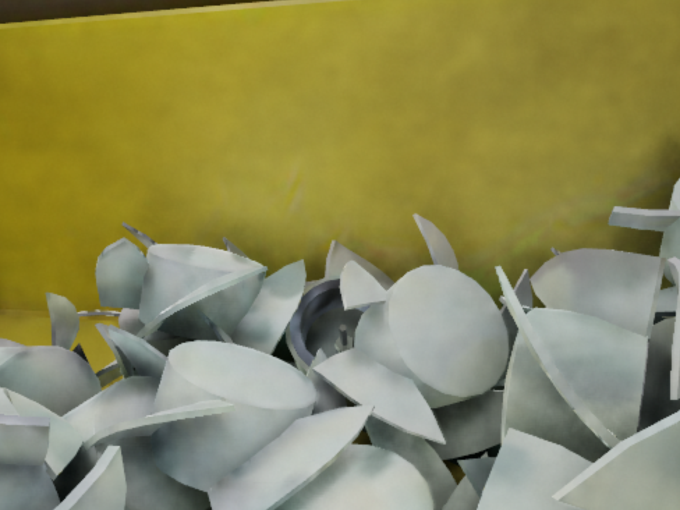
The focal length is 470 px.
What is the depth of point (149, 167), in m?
0.123
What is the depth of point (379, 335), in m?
0.084
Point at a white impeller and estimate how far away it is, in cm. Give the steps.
Pixel: (441, 333)
Endpoints: (340, 279), (500, 381)
Size in pixels = √((500 - 340)² + (381 - 279)²) = 190 px
True size ≈ 3.4 cm
Distance from the camera = focal length · true size / size in pixels = 470 · 3.4 / 190 = 8.4 cm
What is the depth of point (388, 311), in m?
0.082
